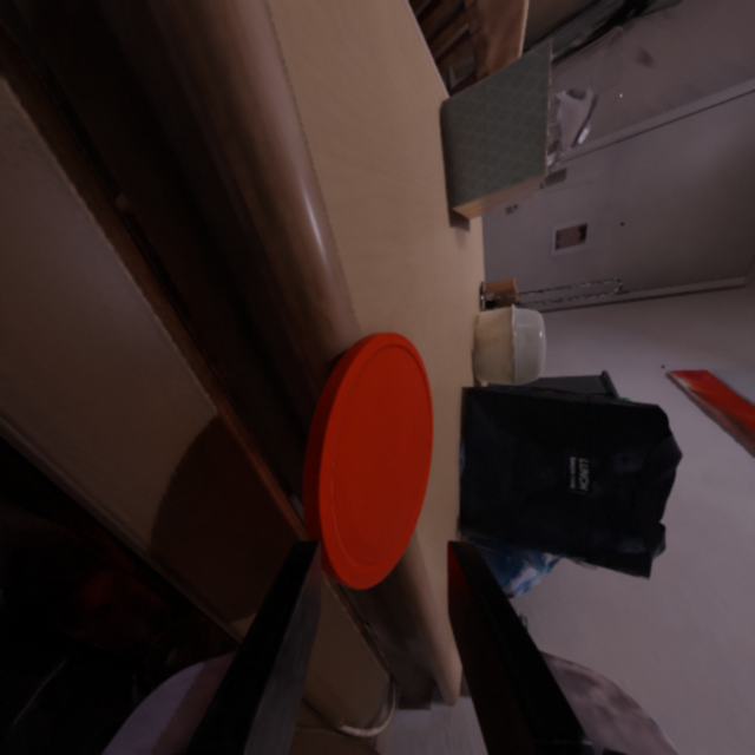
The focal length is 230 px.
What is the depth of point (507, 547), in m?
0.454
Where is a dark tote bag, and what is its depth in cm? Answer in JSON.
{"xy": [513, 461], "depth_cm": 36.7}
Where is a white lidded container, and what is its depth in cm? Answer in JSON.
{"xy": [500, 361], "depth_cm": 53.2}
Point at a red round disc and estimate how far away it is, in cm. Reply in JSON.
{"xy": [375, 455], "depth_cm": 13.5}
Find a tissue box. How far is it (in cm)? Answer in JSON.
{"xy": [517, 93], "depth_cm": 27.5}
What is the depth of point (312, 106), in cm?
10.3
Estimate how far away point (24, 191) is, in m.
0.087
